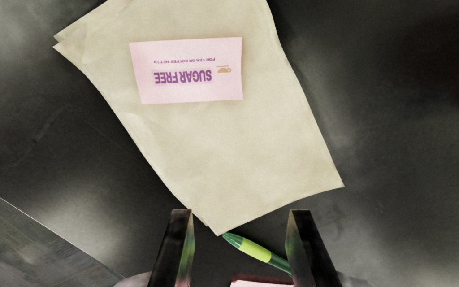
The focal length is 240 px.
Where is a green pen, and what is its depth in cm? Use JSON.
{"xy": [283, 263], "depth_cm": 21.3}
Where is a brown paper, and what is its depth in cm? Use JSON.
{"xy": [274, 128], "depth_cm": 15.7}
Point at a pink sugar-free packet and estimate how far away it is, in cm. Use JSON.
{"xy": [214, 65], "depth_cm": 13.6}
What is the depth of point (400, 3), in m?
0.132
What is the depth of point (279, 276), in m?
0.234
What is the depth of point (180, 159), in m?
0.164
